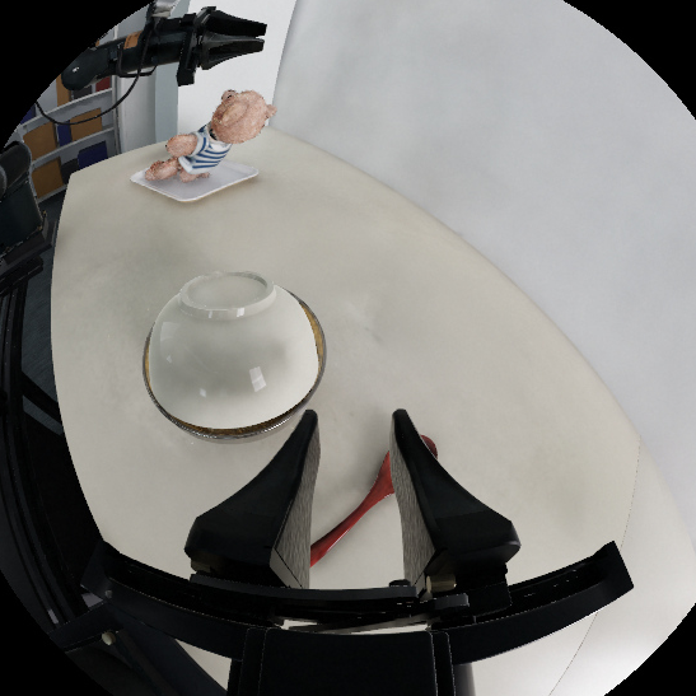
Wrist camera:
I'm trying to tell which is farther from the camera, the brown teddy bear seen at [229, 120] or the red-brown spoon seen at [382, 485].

the brown teddy bear

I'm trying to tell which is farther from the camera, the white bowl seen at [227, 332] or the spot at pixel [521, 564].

the spot at pixel [521, 564]

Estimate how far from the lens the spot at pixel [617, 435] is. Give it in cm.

~32.9 centimeters

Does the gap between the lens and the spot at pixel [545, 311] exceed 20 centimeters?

yep

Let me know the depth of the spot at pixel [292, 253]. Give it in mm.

~369 millimeters

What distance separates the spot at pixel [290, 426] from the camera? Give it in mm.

~236 millimeters

